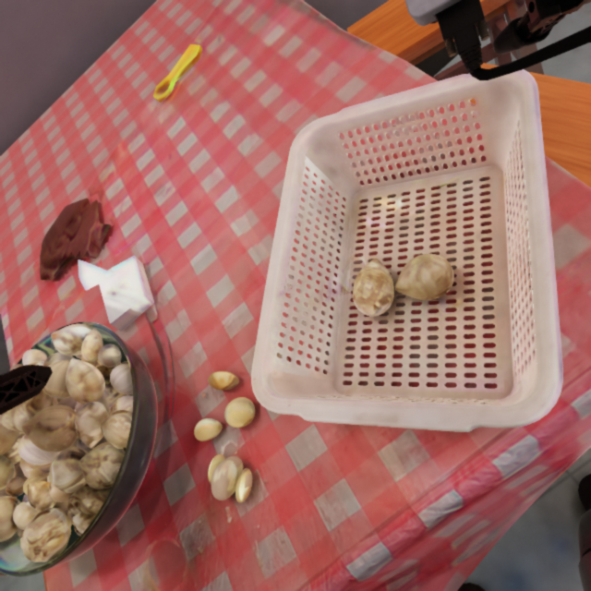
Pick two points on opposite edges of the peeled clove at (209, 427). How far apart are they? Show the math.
Physical span ~ 3.1 cm
Opposite edges: (194, 435), (219, 423)
Span in the image = sqrt((219 - 194)**2 + (435 - 423)**2) = 28 px
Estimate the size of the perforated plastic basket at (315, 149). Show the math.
Physical span ~ 23.1 cm
Opposite edges: (268, 268), (552, 246)
Span in the image = sqrt((552 - 268)**2 + (268 - 246)**2) = 285 px
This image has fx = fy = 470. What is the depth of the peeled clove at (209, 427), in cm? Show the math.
Depth = focal length * physical span / span in the image = 470 * 3.1 / 28 = 52.0 cm
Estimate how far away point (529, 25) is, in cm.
27.7
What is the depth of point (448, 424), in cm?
30.9
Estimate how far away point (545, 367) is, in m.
0.30
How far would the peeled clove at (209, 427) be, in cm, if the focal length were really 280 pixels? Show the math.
Depth = focal length * physical span / span in the image = 280 * 3.1 / 28 = 31.0 cm
